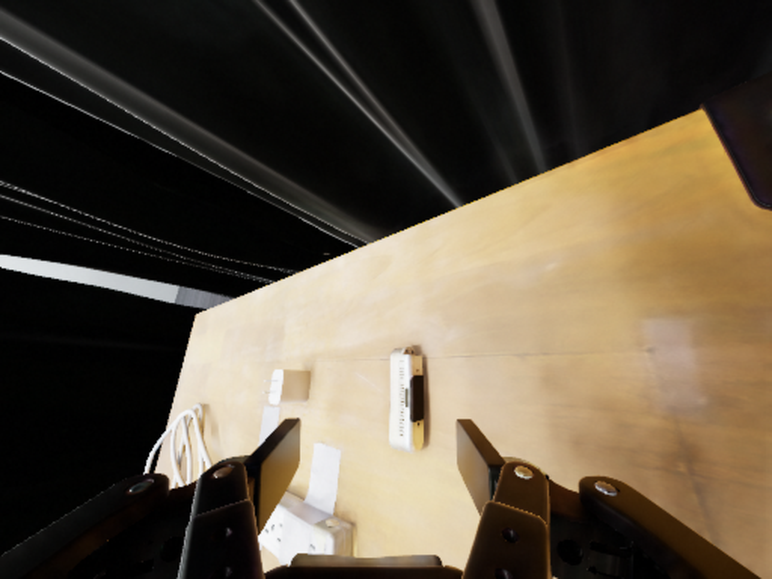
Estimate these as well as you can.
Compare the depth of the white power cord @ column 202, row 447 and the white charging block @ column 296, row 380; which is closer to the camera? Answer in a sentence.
The white charging block is the nearer one.

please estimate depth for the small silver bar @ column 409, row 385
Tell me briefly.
Close to 22.1 centimeters.

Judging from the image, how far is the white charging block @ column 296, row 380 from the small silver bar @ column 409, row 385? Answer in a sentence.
The distance is about 17.8 centimeters.

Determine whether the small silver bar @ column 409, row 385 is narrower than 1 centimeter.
No.

